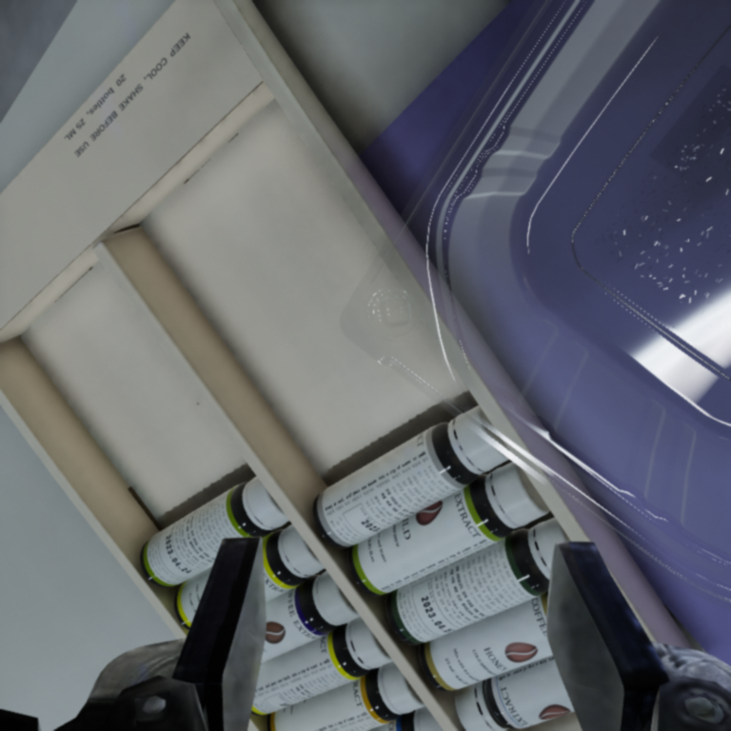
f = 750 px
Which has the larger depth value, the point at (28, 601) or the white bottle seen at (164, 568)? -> point at (28, 601)
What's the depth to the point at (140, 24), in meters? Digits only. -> 0.265
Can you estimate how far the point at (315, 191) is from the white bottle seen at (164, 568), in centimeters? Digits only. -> 16.6
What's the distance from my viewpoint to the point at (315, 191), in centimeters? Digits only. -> 26.0
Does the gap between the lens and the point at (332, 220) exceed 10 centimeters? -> Yes.
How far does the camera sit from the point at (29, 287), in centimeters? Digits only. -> 28.4
